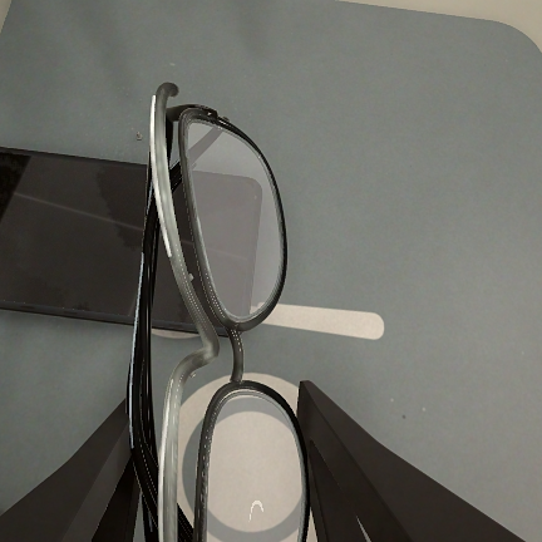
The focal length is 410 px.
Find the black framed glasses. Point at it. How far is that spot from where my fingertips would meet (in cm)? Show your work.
Where the fingertips would meet: at (220, 404), depth ≈ 11.2 cm
Black framed glasses: at (247, 216), depth ≈ 11.0 cm
Forward = object depth - fingertip depth = 11.0 - 11.2 = -0.2 cm
Right of the fingertips ≈ 0.7 cm
Down from the fingertips ≈ -5.1 cm
Straight-line distance = sqrt(forward^2 + right^2 + down^2) = sqrt((-0.2)^2 + 0.7^2 + (-5.1)^2) = 5.2 cm
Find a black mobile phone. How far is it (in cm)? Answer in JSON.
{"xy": [53, 260], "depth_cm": 17.4}
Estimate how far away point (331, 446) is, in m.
0.081
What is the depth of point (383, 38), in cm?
23.0
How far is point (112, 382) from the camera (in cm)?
16.8
